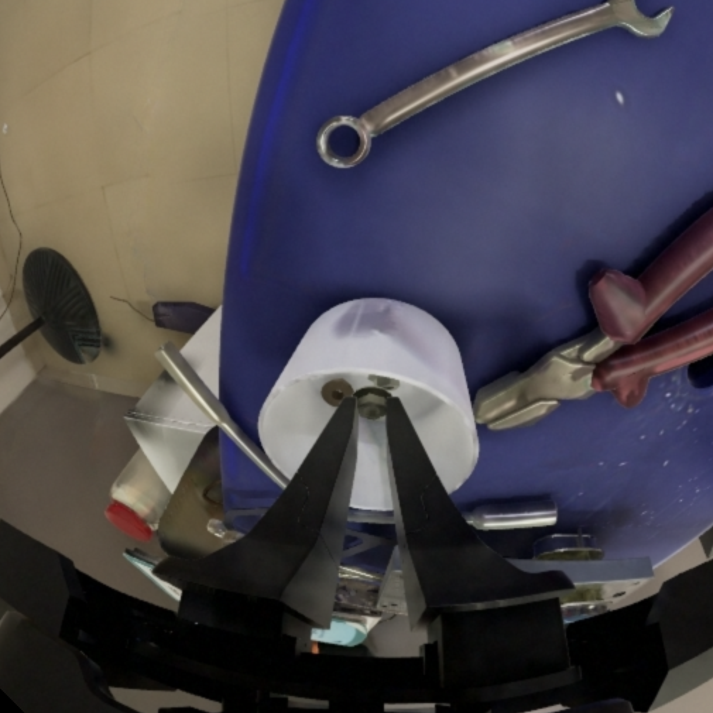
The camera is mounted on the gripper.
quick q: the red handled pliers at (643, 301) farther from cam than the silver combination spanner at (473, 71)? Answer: yes
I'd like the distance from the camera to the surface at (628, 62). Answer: about 6.5 cm
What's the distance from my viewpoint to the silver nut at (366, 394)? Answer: about 12.0 cm
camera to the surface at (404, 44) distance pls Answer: about 7.9 cm
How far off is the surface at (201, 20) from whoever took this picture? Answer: about 55.5 cm
